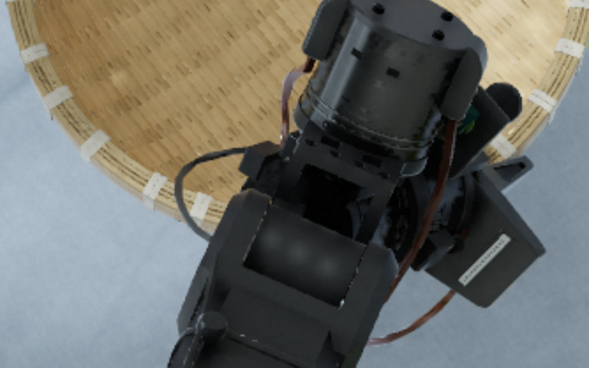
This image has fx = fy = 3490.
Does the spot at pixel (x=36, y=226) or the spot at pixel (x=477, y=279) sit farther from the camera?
The spot at pixel (x=36, y=226).
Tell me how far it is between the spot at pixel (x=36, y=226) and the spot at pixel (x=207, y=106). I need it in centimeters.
Approximately 18 centimeters.
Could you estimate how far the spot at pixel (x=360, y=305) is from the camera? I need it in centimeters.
Approximately 138 centimeters.
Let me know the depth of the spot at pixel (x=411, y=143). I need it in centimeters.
Approximately 145 centimeters.
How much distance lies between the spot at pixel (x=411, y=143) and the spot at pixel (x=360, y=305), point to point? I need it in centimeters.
Approximately 10 centimeters.
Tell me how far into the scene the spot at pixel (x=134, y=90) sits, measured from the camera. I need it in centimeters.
Approximately 169 centimeters.
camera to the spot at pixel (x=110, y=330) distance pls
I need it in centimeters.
Approximately 181 centimeters.
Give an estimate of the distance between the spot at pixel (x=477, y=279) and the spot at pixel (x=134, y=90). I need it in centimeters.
Approximately 23 centimeters.
